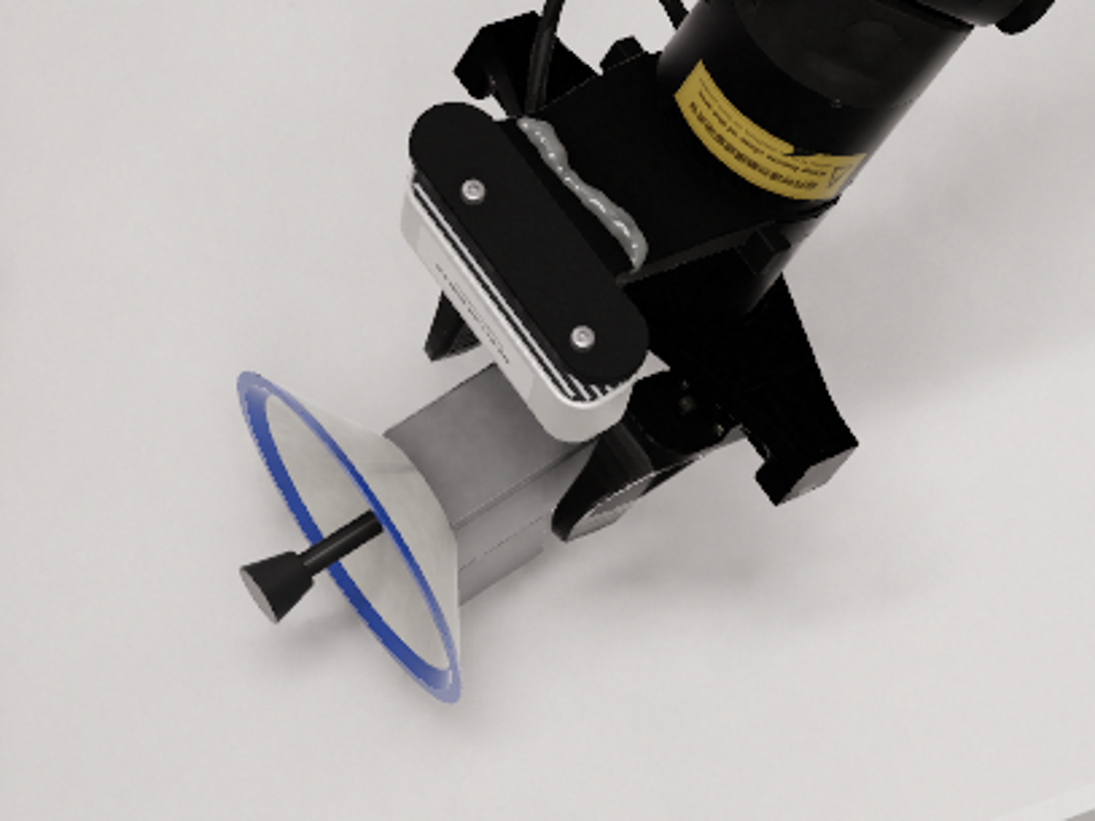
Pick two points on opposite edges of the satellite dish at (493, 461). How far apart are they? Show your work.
True size ≈ 8.5 cm
Edge pixels: (247, 424), (524, 563)
Apparent size = √((524 - 247)² + (563 - 424)²) = 310 px
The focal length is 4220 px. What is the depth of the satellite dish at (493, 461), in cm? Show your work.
Distance = focal length · true size / apparent size = 4220 · 8.5 / 310 = 115.7 cm
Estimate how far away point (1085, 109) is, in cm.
125.0
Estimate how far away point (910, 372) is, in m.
1.211
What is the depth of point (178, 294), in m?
1.188
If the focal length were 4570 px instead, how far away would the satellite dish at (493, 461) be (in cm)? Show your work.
Distance = focal length · true size / apparent size = 4570 · 8.5 / 310 = 125.3 cm
